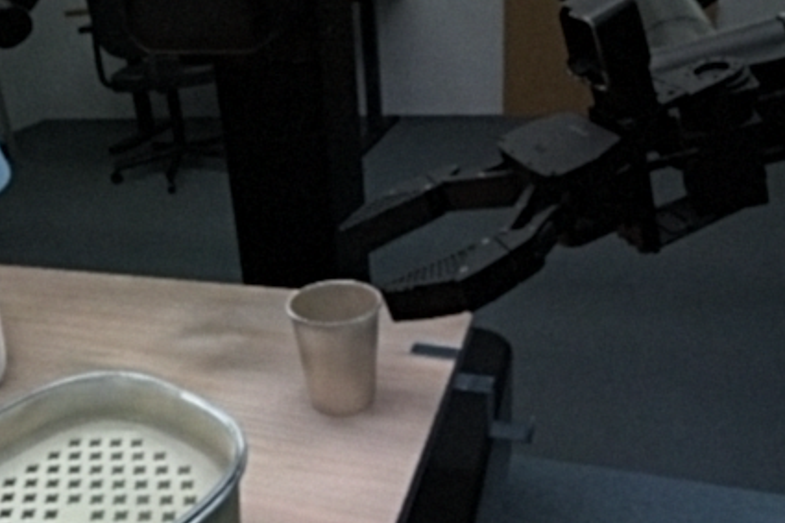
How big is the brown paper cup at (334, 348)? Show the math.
Actual size ≈ 10.2 cm
Endpoints: (334, 281), (334, 417)
Apparent size = 417 − 281 = 136 px
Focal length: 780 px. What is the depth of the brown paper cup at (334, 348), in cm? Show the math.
Depth = focal length × actual size / apparent size = 780 × 10.2 / 136 = 58.5 cm
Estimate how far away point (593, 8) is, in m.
0.436
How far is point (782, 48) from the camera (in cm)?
50.2
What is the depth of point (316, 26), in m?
0.910
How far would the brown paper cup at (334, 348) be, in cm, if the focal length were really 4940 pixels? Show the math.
Depth = focal length × actual size / apparent size = 4940 × 10.2 / 136 = 370.5 cm
